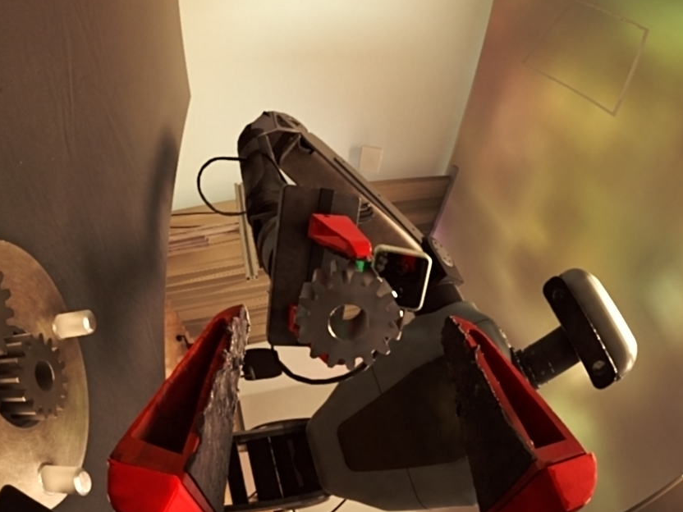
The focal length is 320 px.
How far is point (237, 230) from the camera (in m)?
1.194
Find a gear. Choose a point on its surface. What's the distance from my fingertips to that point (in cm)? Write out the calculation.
Where the fingertips would meet: pixel (350, 329), depth ≈ 10.4 cm
Gear: pixel (351, 290), depth ≈ 12.1 cm
Forward = object depth - fingertip depth = 12.1 - 10.4 = 1.7 cm
Right of the fingertips ≈ 0.2 cm
Down from the fingertips ≈ -1.1 cm
Distance = √(forward² + right² + down²) = √(1.7² + 0.2² + (-1.1)²) = 2.0 cm
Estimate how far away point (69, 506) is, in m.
0.104
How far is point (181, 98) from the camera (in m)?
0.722
